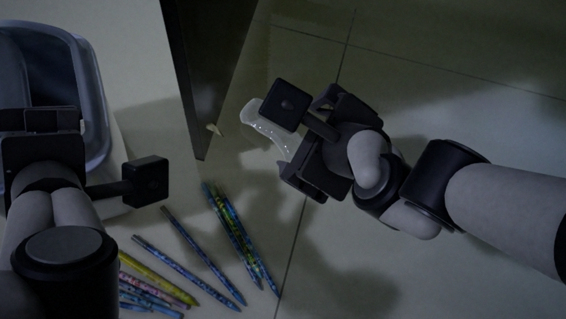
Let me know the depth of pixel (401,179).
46.9cm
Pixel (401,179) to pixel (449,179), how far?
5.2cm
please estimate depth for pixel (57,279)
32.2cm
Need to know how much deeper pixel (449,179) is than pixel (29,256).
9.4cm
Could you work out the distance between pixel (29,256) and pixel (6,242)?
8.9cm
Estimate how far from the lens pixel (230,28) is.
74.4cm
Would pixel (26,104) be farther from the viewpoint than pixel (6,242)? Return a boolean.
True
